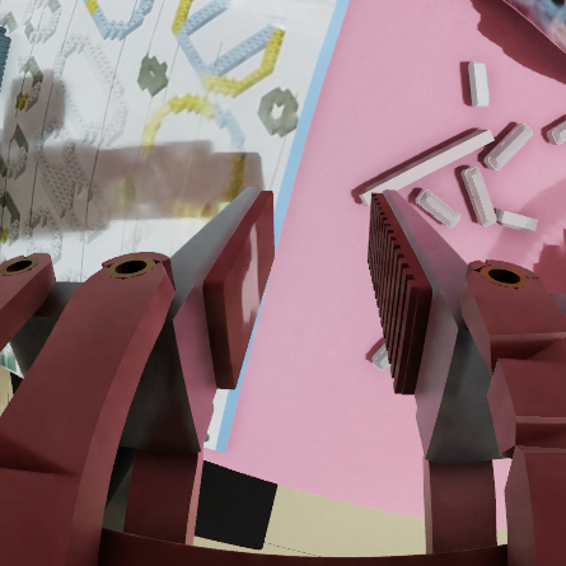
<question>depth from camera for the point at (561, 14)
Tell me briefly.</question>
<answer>The distance from the camera to the point at (561, 14) is 10.9 cm.</answer>
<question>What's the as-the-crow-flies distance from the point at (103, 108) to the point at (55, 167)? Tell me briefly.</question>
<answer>Measured in 3D, the distance from the point at (103, 108) to the point at (55, 167) is 3.9 cm.</answer>
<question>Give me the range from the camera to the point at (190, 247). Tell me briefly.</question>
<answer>Looking through the camera, the point at (190, 247) is about 6.7 cm away.</answer>
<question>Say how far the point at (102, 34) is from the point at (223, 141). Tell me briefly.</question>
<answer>Measured point to point, the point at (102, 34) and the point at (223, 141) are 8.5 cm apart.</answer>
